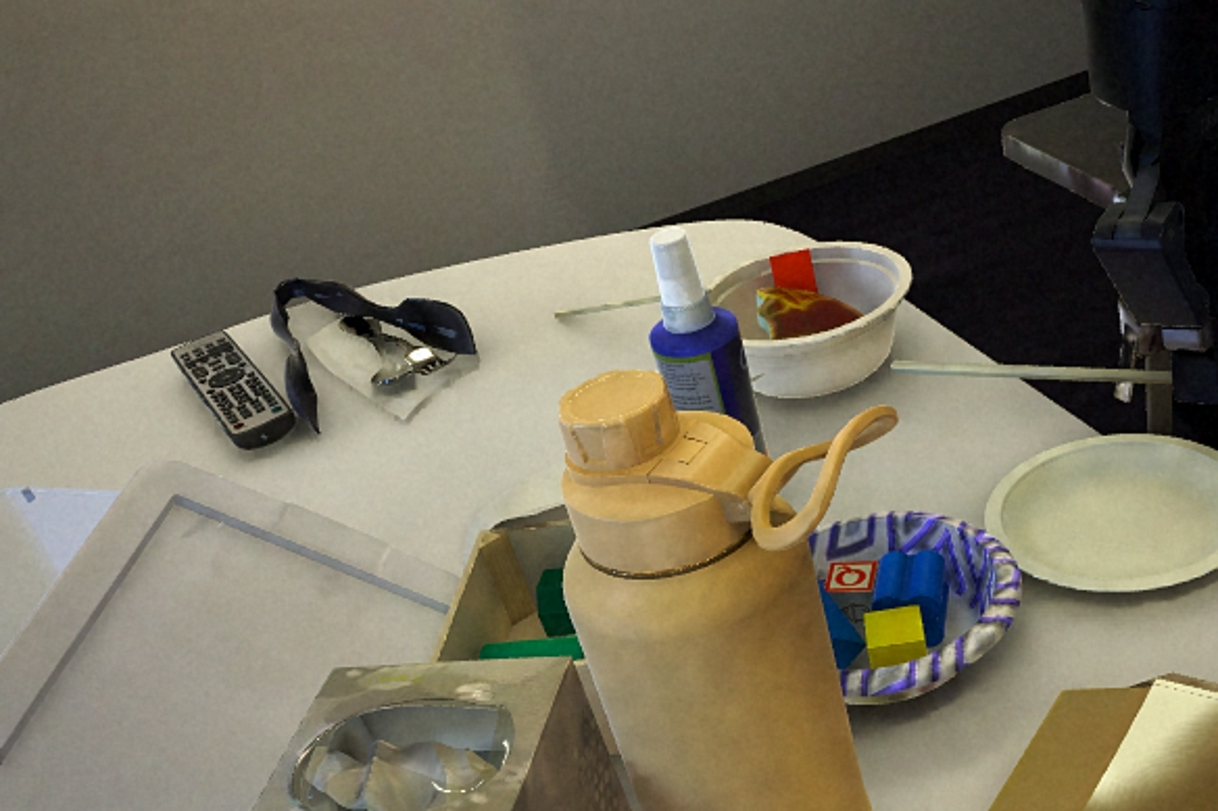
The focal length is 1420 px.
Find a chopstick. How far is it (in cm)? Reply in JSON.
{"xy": [960, 370], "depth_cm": 64.8}
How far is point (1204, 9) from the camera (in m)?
0.477
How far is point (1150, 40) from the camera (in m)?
0.486
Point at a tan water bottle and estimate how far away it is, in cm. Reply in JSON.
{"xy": [764, 784], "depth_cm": 52.9}
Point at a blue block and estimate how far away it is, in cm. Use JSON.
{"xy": [893, 578], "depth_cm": 73.8}
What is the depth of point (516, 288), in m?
1.226
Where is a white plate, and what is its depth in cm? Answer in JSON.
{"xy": [1164, 518], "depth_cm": 79.7}
